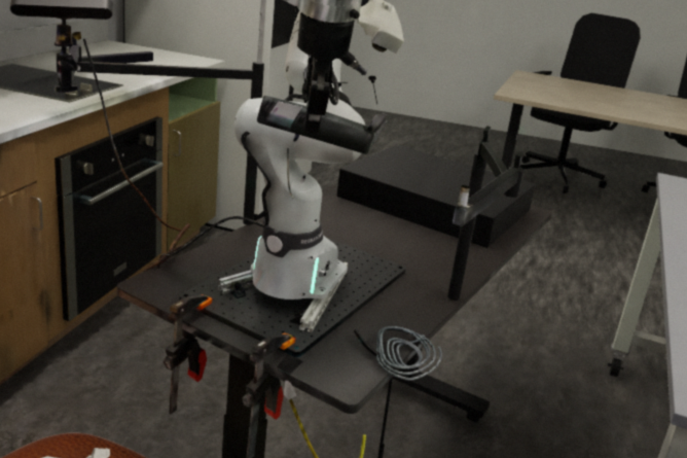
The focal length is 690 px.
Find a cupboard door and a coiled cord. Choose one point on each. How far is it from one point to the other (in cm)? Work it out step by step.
Cupboard door: at (187, 133), depth ~ 292.3 cm
Coiled cord: at (418, 351), depth ~ 133.4 cm
Offset in the image plane ~ 98.1 cm
Depth offset = 292.3 - 133.4 = 158.9 cm
Distance = sqrt(offset in the image plane**2 + depth offset**2) = sqrt(98.1**2 + 158.9**2) = 186.7 cm
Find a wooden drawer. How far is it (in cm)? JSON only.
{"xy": [15, 166], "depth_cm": 197.4}
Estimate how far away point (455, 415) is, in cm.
234.0
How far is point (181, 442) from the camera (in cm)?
208.7
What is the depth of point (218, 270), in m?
1.555
